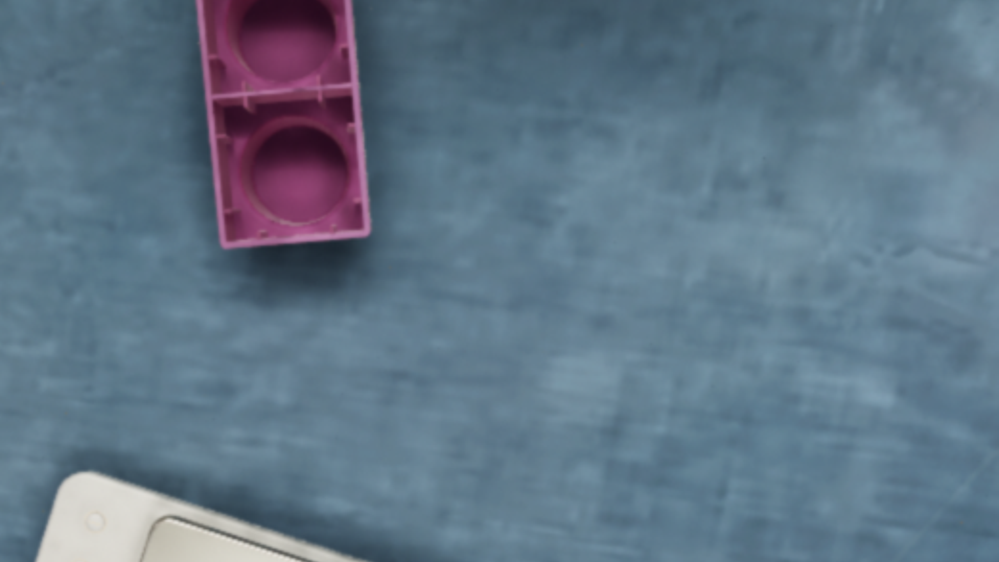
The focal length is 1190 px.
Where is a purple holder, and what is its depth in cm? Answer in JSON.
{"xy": [290, 14], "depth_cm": 27.6}
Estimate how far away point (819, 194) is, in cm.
28.3
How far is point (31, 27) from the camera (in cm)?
27.7
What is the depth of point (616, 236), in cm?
28.3
